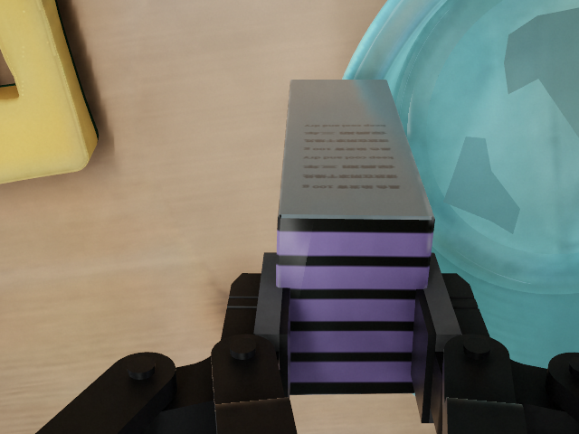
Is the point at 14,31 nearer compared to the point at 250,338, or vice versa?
the point at 250,338

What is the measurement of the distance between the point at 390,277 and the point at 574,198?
240mm

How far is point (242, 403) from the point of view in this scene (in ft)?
0.421

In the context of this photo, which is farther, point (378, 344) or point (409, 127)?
point (409, 127)

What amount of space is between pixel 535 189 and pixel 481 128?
41 millimetres

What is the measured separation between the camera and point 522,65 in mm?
352

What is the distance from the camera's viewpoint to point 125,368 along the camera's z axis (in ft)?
0.476

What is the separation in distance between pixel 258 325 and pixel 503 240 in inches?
10.10

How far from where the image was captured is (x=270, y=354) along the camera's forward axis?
0.148 meters

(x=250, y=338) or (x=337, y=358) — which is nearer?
(x=250, y=338)

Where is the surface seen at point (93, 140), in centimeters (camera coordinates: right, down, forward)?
(-8.8, -3.5, 36.2)

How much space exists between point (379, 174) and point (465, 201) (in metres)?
0.206

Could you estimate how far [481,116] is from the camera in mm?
363

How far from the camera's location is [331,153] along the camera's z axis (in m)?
0.198

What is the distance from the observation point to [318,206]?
0.555 ft

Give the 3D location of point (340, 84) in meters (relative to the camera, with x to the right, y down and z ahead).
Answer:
(0.016, -0.042, 0.253)

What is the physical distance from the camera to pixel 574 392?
0.450ft
